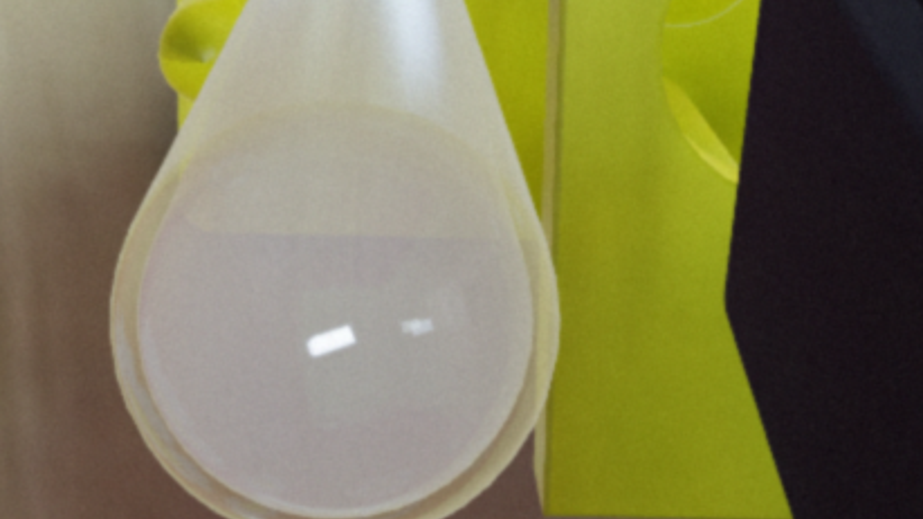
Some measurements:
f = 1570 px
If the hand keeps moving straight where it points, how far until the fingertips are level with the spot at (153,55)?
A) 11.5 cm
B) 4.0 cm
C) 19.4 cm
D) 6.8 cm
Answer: A
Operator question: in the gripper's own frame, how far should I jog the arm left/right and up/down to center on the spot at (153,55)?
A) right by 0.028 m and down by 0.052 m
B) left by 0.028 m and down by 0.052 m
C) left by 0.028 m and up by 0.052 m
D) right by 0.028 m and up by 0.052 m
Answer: B
